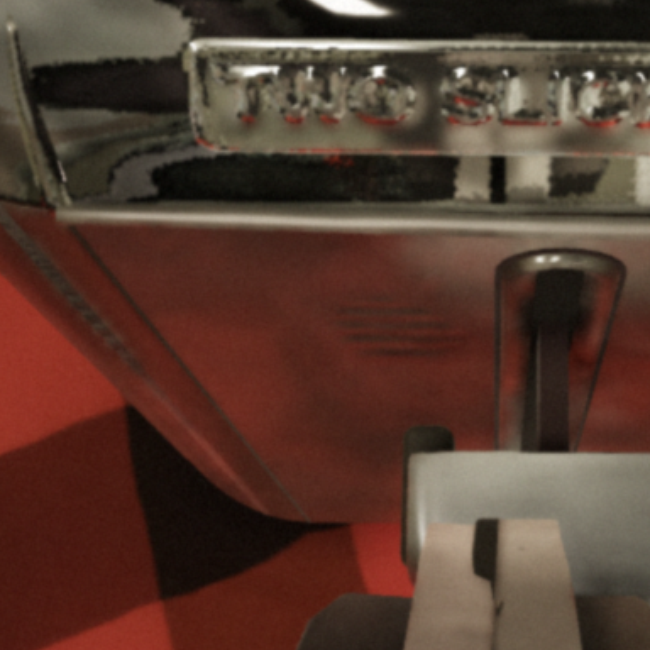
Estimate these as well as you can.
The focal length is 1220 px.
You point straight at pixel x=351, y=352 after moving 16 mm left and 16 mm up.
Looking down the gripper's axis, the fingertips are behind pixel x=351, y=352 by 37 mm.
